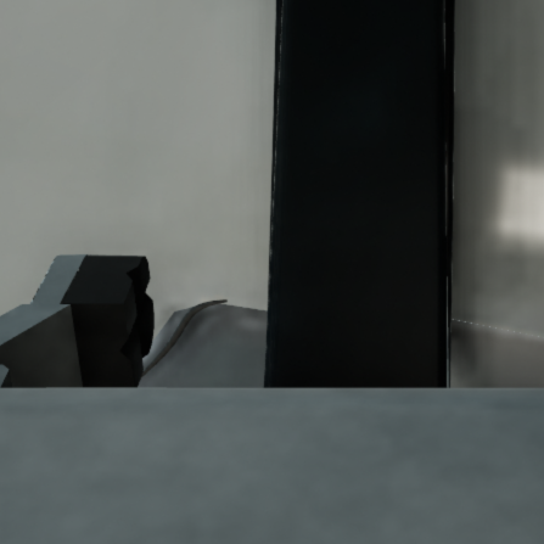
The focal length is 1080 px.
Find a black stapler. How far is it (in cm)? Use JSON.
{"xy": [347, 275], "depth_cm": 17.5}
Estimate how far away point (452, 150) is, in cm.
21.5
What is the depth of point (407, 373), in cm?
17.5
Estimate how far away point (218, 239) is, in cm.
22.8
